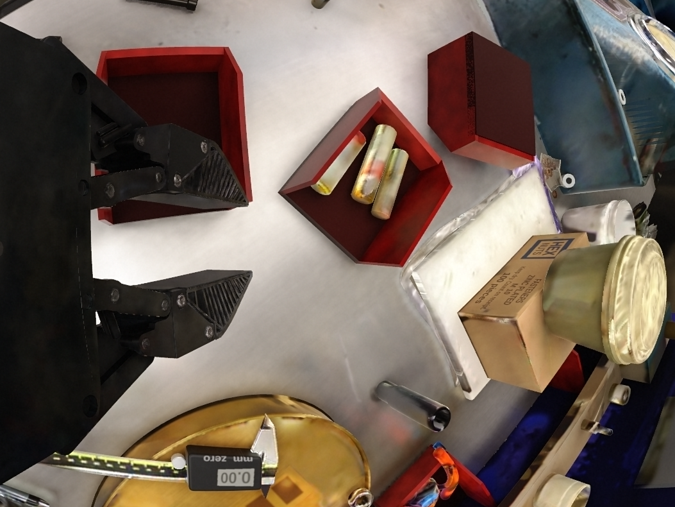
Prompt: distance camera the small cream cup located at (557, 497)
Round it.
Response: about 33 cm

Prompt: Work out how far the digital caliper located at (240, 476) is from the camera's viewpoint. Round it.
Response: about 26 cm

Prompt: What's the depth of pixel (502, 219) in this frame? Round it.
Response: about 46 cm

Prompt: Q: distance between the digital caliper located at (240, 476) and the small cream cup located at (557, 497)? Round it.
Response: about 34 cm

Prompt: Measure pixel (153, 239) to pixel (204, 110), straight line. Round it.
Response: about 11 cm

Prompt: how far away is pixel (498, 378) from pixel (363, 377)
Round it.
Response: about 18 cm

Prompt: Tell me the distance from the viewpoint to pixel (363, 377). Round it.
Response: about 38 cm

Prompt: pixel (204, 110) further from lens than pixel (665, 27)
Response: no

